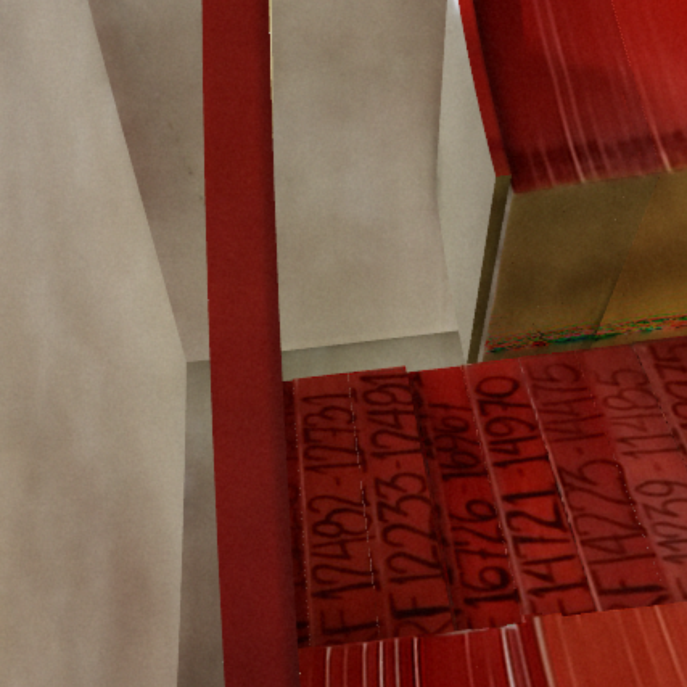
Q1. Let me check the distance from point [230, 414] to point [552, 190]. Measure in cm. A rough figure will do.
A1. approximately 42 cm

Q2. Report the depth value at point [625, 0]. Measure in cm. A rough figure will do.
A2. approximately 55 cm

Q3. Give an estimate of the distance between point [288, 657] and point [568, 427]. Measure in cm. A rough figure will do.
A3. approximately 45 cm

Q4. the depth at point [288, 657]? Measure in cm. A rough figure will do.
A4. approximately 9 cm

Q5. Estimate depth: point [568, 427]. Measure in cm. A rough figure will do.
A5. approximately 53 cm

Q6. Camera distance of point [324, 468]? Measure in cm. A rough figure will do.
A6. approximately 51 cm

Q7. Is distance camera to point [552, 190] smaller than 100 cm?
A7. yes

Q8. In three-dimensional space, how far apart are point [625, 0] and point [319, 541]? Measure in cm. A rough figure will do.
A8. approximately 34 cm

